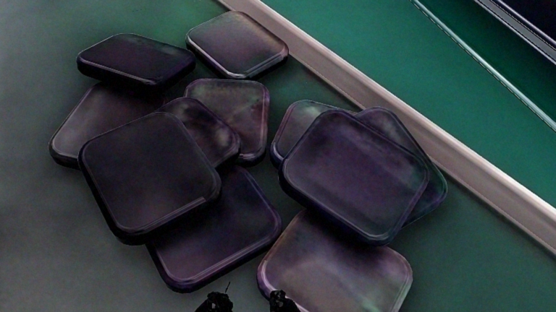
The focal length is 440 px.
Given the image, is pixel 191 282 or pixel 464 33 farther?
pixel 464 33

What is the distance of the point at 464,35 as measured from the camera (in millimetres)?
226

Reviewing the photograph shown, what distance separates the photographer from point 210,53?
20.9 cm

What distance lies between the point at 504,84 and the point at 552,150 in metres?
0.04

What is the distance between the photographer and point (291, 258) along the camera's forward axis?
0.15 meters

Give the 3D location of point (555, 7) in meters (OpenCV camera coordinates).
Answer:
(0.116, -0.062, 0.184)

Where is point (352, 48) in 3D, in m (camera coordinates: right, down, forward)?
(0.038, -0.054, 0.223)

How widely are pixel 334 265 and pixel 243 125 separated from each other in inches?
2.73

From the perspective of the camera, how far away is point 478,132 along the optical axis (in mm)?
191

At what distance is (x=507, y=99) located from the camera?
20.4cm

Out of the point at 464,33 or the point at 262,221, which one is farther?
the point at 464,33

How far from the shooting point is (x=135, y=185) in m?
0.14

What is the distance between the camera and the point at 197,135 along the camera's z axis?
0.17m

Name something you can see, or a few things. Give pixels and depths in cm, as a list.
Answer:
- dark case [167,172]: 14.6 cm

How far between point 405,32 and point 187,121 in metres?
0.13

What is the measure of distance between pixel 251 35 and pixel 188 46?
31 mm

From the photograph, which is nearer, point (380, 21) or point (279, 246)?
point (279, 246)

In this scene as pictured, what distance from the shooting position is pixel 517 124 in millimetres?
195
